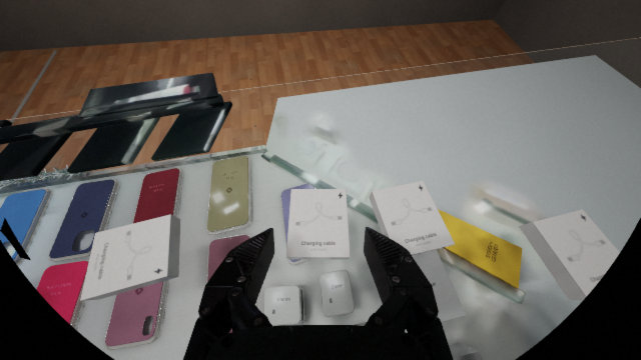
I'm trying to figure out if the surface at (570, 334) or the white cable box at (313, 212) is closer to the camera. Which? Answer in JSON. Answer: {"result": "surface at (570, 334)"}
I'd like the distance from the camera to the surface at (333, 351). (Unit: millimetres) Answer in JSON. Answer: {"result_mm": 74}
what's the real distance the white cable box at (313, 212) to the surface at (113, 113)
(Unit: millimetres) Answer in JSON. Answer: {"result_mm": 306}
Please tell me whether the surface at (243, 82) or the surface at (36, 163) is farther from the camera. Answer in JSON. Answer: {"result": "surface at (243, 82)"}
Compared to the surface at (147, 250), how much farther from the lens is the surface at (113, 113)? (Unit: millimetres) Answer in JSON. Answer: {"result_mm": 61}
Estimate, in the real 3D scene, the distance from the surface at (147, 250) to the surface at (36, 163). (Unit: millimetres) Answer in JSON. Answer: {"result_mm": 213}
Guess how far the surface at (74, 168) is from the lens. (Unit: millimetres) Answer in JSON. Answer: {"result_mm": 261}
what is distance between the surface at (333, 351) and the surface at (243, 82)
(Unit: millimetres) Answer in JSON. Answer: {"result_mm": 2092}
